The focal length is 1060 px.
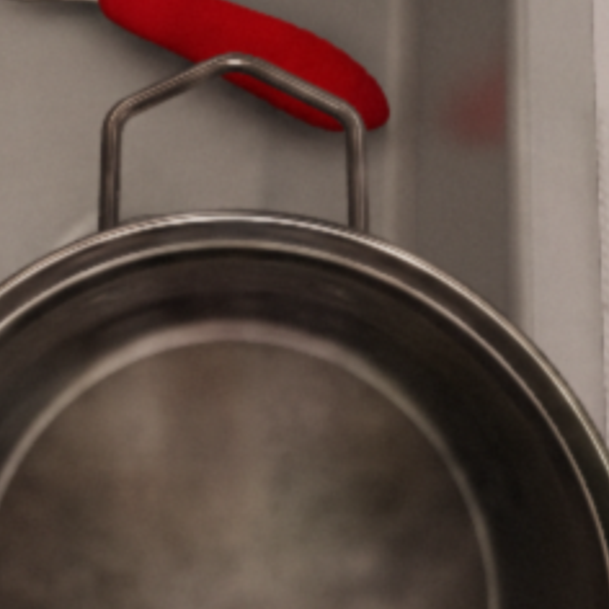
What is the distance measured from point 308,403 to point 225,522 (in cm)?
2.1

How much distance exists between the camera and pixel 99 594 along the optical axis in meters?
0.16

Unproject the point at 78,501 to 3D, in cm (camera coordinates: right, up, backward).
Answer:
(-3.4, -2.9, -15.9)

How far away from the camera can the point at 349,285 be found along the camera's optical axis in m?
0.15

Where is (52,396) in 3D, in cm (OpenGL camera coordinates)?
(-3.8, -1.4, -16.1)

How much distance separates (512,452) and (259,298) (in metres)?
0.04

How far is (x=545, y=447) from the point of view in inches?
5.54

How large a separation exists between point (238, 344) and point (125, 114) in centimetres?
4.1

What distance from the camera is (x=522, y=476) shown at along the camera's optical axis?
0.15 m

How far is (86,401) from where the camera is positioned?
16.2 cm

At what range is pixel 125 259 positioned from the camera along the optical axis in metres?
0.14

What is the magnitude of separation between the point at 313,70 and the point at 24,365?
0.14m

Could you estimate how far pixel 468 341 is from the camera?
0.14 metres

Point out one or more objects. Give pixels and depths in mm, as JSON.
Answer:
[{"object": "silver metal pot", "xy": [416, 522], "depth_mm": 162}]

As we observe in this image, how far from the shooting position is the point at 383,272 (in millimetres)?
142
